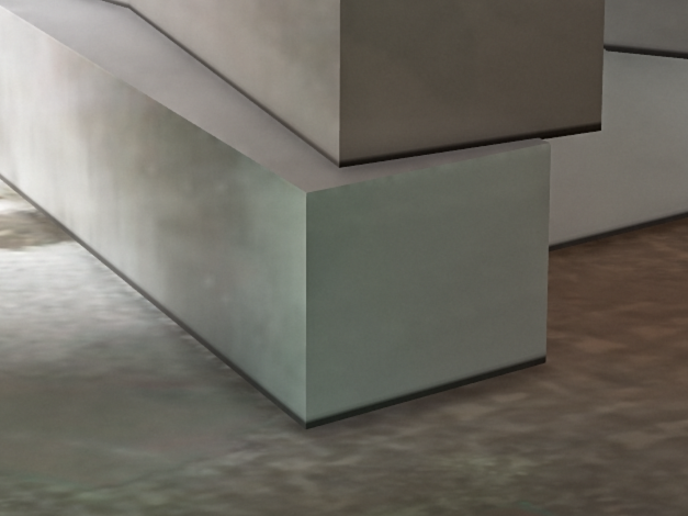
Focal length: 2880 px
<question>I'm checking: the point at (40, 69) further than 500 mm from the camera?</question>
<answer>Yes</answer>
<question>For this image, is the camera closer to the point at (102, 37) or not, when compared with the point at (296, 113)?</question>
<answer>No</answer>
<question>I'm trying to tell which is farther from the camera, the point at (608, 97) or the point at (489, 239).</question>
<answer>point at (608, 97)</answer>
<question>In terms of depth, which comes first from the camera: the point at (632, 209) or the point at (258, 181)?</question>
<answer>point at (258, 181)</answer>
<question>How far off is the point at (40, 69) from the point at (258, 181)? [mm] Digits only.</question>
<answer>174</answer>
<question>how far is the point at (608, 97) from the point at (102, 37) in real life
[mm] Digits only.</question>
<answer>135</answer>
